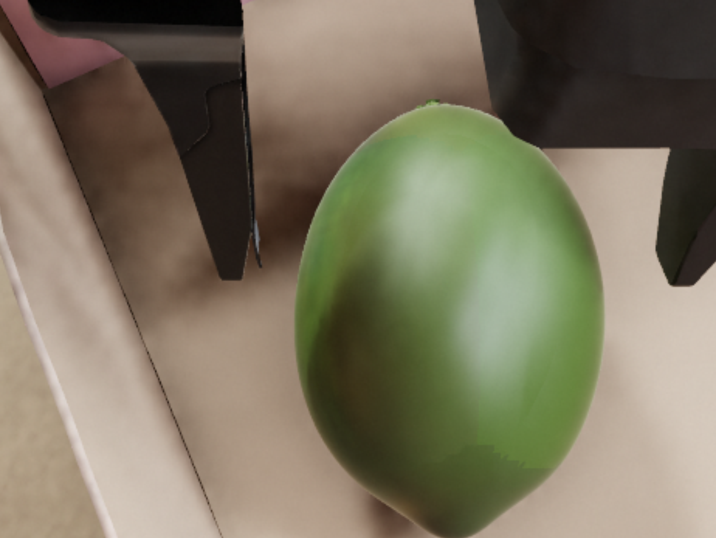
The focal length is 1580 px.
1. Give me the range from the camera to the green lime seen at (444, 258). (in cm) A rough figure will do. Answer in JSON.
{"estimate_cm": 28}
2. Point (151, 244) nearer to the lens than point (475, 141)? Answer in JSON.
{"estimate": false}
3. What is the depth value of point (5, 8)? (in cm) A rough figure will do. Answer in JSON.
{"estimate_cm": 32}
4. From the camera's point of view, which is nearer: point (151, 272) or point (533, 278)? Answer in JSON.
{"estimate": "point (533, 278)"}
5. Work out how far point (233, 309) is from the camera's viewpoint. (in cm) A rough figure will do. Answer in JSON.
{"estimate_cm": 34}
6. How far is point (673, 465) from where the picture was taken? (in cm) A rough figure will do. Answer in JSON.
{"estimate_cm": 33}
